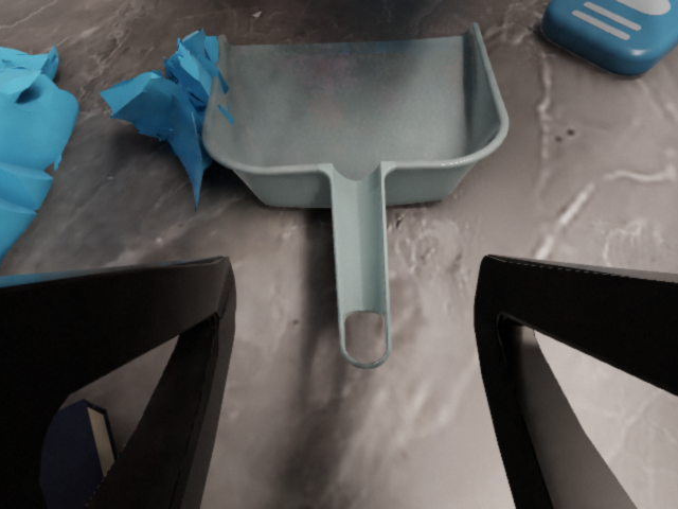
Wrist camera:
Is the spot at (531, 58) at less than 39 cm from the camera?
Yep
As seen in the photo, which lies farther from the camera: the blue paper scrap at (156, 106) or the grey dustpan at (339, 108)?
I'd go with the grey dustpan.
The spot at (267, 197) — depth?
Roughly 18.3 cm from the viewpoint.
